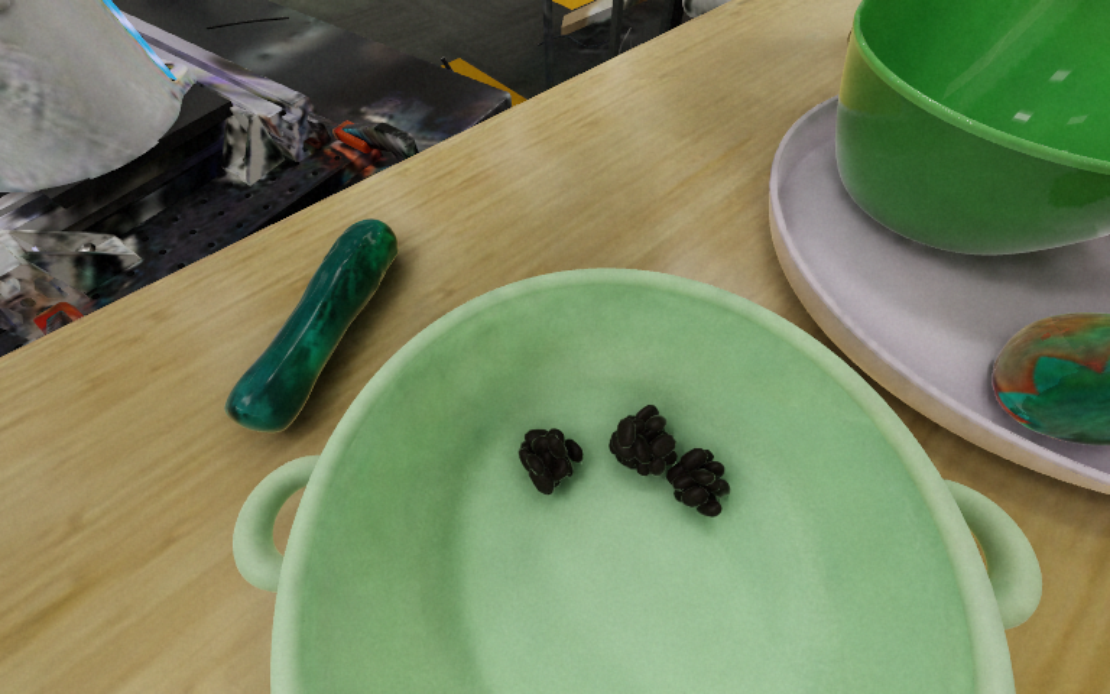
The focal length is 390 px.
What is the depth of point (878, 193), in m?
0.180
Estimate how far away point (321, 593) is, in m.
0.093
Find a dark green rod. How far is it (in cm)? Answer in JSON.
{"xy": [288, 385], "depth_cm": 14.9}
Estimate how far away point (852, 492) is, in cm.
11.4
